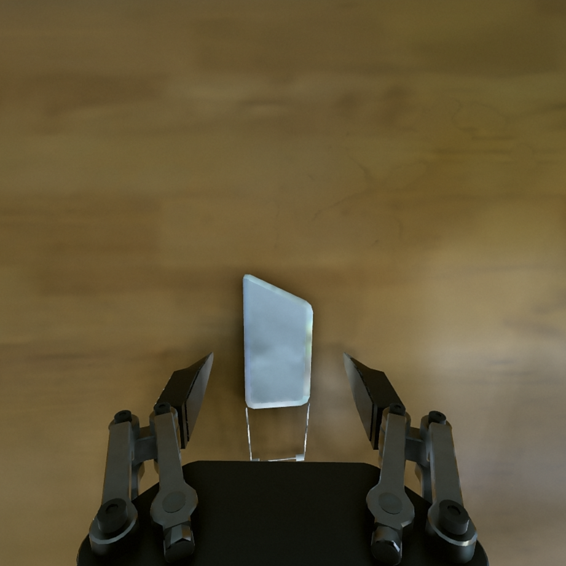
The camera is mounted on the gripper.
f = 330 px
(1) Report the depth value at the slanted flat block located at 269,316. Tell me briefly.
Solution: 20.0 cm or so.
(2) Report the depth value at the spot at 374,203. Tell me briefly.
Solution: 22.8 cm or so.
(3) Report the depth value at the spot at 153,400. Tell me briefly.
Solution: 20.7 cm or so.
(4) Report the depth value at the spot at 500,521. Tell me briefly.
Solution: 20.0 cm or so.
(5) Report the depth value at the spot at 120,319. Tell me briefly.
Solution: 21.4 cm or so.
(6) Report the depth value at the spot at 83,157. Tell me briefly.
Solution: 23.1 cm or so.
(7) i need the depth for the spot at 356,414
Tell me briefly.
Solution: Approximately 20.7 cm.
(8) I'd like the distance from the camera to the spot at 174,243. Answer in a sentence.
Solution: I'd say 22.2 cm.
